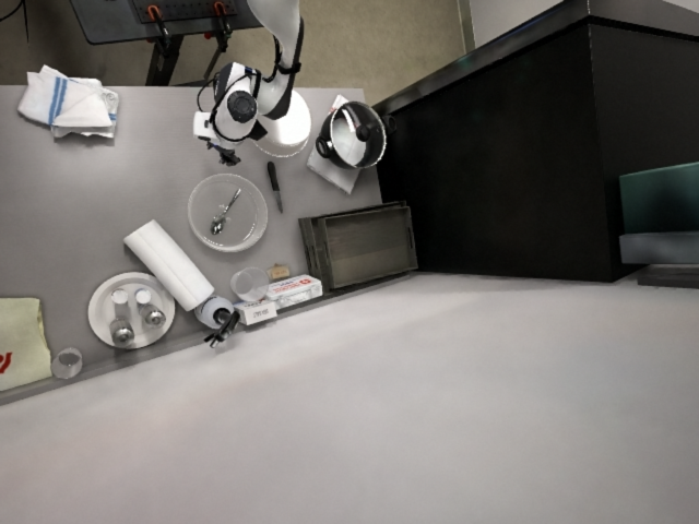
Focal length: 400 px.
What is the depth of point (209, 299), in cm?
122.2
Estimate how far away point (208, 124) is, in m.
1.015
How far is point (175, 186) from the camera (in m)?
1.270
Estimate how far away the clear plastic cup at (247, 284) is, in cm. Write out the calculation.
Real size ≈ 12.0 cm
Edges: (230, 284), (268, 284)
Apparent size = 268 - 230 = 38 px
Depth = focal length × real size / apparent size = 400 × 12.0 / 38 = 126.3 cm
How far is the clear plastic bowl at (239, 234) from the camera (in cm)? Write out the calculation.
Real size ≈ 25.3 cm
Edges: (187, 212), (267, 212)
Apparent size = 267 - 187 = 80 px
Depth = focal length × real size / apparent size = 400 × 25.3 / 80 = 126.5 cm
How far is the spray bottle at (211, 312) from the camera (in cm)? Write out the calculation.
Real size ≈ 9.4 cm
Edges: (203, 322), (224, 298)
Apparent size = √((224 - 203)² + (322 - 298)²) = 32 px
Depth = focal length × real size / apparent size = 400 × 9.4 / 32 = 117.5 cm
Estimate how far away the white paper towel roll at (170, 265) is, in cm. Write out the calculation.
Real size ≈ 27.5 cm
Edges: (138, 229), (203, 301)
Apparent size = √((203 - 138)² + (301 - 229)²) = 97 px
Depth = focal length × real size / apparent size = 400 × 27.5 / 97 = 113.4 cm
